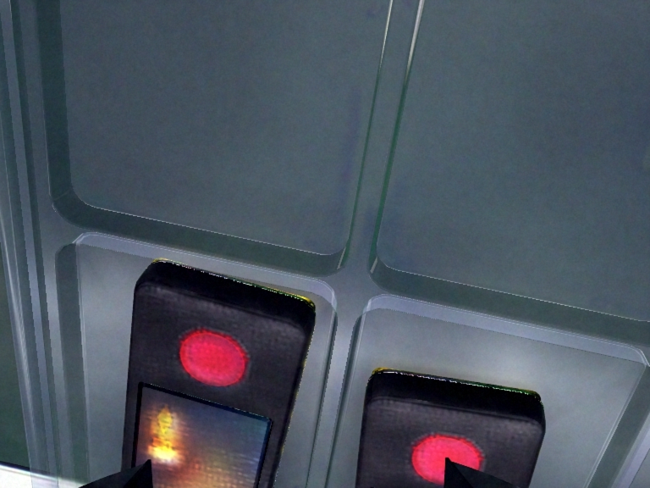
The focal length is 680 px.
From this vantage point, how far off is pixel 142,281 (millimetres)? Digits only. 200
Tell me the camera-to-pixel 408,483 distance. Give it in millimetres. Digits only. 220
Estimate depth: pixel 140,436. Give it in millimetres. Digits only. 232
